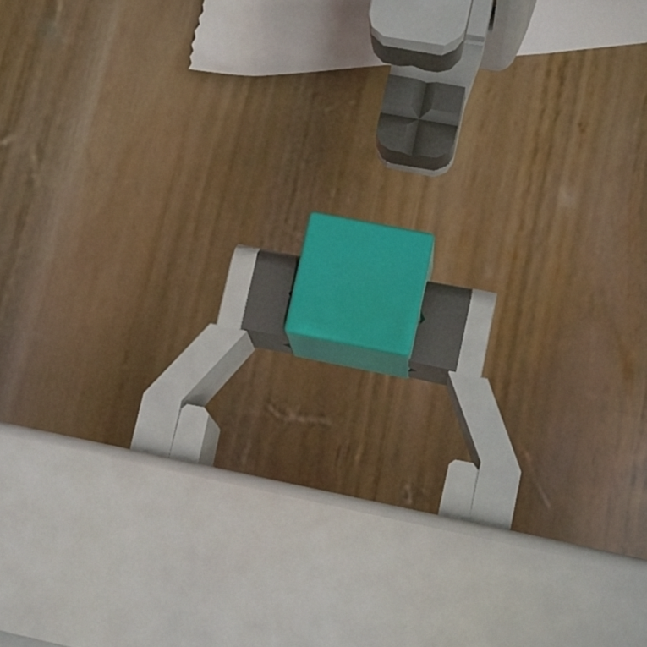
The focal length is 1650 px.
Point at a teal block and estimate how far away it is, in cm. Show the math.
Position in the image: (370, 269)
Edge pixels: (295, 281), (420, 306)
Size in pixels = sqrt((420 - 295)^2 + (306 - 281)^2) = 127 px
Physical size ≈ 2.5 cm
Depth = focal length * physical size / size in pixels = 1650 * 2.5 / 127 = 32.5 cm
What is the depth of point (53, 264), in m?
0.564
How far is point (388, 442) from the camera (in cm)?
53.9
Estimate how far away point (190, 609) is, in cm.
30.9
